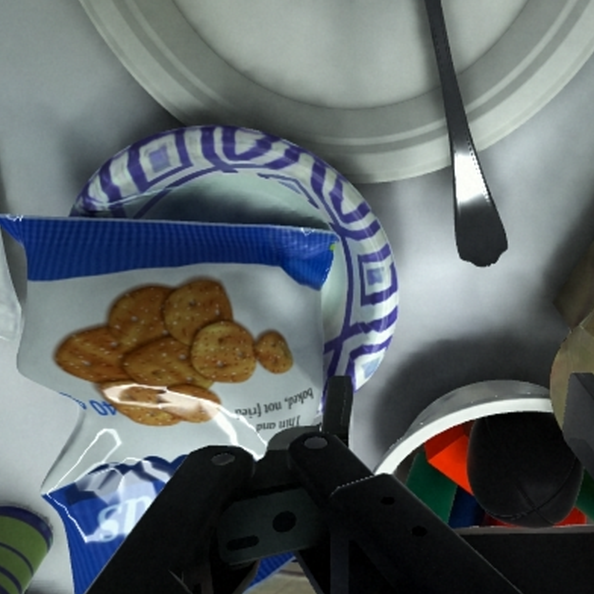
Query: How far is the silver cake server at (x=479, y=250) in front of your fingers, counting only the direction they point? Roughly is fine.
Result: 8cm
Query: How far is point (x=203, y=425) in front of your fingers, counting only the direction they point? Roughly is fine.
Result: 6cm
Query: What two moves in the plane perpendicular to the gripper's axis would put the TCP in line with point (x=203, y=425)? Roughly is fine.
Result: Left: 10cm, then down: 4cm
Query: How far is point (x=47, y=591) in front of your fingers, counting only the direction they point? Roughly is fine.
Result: 18cm
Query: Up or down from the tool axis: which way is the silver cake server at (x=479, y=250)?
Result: Up
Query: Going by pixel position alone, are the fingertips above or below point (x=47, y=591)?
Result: Above
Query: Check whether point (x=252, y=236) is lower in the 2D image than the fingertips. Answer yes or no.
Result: No
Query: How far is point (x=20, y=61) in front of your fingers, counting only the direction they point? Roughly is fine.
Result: 11cm
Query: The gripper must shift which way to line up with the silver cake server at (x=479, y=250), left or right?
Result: Right
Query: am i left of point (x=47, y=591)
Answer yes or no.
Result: No
